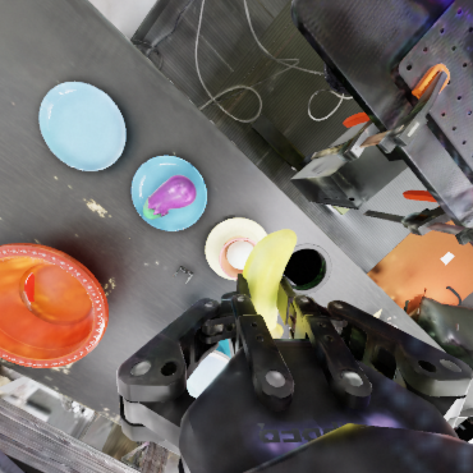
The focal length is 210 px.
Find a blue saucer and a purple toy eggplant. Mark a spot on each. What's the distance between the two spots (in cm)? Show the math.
Blue saucer: pixel (95, 125), depth: about 26.0 cm
Purple toy eggplant: pixel (159, 201), depth: about 25.8 cm
Gap across the image: about 12.4 cm
Depth gap = 26.0 - 25.8 = 0.2 cm
Straight-line distance = sqrt(gap across the image^2 + depth gap^2) = sqrt(12.4^2 + 0.2^2) = 12.4 cm
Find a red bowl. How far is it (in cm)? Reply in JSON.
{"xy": [21, 295], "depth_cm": 30.5}
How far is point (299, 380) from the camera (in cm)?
7.4
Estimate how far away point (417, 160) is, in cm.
29.5
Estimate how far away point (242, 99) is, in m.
0.93
